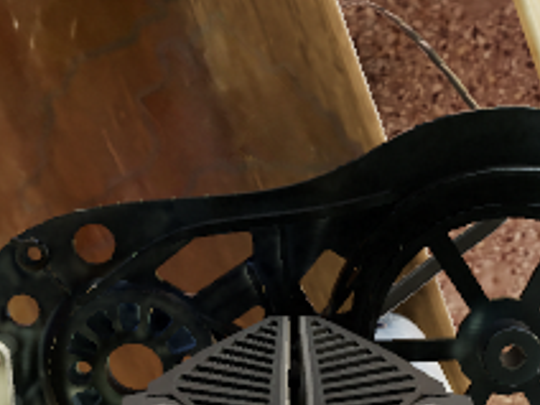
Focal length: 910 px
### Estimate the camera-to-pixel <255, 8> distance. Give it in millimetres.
291 mm

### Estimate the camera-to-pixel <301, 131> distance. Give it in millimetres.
299 mm

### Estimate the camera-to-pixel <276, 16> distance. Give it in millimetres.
292 mm

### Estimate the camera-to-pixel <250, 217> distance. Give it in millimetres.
207 mm

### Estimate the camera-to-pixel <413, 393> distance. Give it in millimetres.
167 mm

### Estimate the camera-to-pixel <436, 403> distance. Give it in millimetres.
164 mm

